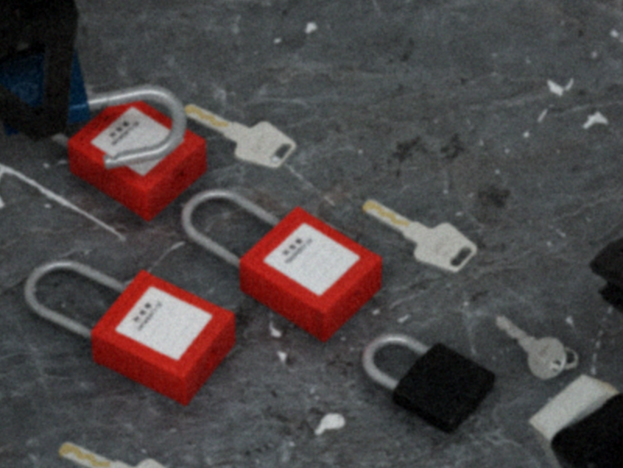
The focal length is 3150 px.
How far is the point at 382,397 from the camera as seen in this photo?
126.0 cm

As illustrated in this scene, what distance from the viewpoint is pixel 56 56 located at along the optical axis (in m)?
1.207

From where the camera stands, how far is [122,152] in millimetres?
1261

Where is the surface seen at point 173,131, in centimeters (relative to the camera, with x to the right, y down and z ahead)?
(-5.5, -4.1, 126.0)

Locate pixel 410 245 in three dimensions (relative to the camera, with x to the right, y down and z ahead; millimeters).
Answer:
(41, 5, 1312)

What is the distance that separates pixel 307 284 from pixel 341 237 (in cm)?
2.9

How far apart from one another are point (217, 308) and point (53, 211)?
0.331 feet

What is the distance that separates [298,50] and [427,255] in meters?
0.131

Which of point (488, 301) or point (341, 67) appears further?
point (341, 67)

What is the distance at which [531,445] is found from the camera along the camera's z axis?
4.085 feet

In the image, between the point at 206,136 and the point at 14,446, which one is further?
the point at 206,136

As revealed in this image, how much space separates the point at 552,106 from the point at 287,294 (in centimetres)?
16.7

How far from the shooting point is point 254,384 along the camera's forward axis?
1264 millimetres

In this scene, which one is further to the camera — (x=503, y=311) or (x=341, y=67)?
(x=341, y=67)

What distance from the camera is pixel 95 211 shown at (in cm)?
132.4

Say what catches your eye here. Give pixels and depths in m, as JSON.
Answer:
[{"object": "red padlock", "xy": [175, 322], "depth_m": 1.258}, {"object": "black padlock", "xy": [457, 382], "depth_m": 1.248}, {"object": "blue padlock", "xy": [89, 102], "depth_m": 1.250}]

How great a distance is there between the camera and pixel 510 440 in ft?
4.090

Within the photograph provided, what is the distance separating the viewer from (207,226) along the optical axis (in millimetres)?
1318
